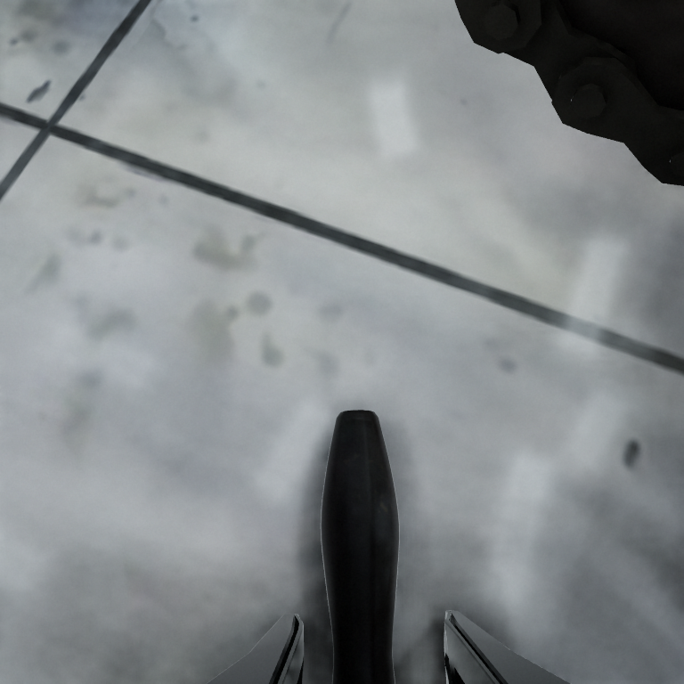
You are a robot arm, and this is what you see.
1. Give me the range from the camera to the black handled screwdriver located at (359,476).
0.157 meters
2. between point (571,167) and point (634,576) which is further from camera
Point (571,167)
3. I need to know which of point (265,175) and point (225,436) is farther from the camera.
Point (265,175)
4. Is it the case that point (118,578) lies farther from the camera than point (156,348)? (Y/N)
N
5. Checking: how far is point (140,334) from my camera right now?
0.197 meters
6. What is the direct line distance between the black handled screwdriver located at (359,476) and point (225,436)?
0.052 meters
